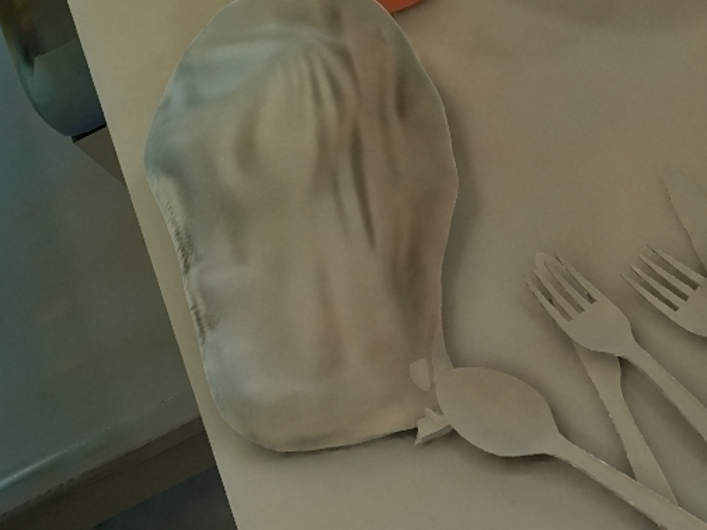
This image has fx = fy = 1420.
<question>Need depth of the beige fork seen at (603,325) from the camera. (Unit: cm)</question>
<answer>approximately 60.1 centimetres</answer>
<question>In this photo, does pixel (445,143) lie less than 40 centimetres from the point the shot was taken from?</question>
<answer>no</answer>
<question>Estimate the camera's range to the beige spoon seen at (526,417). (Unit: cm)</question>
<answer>approximately 58.9 centimetres</answer>
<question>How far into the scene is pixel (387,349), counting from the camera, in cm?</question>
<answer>approximately 60.2 centimetres</answer>
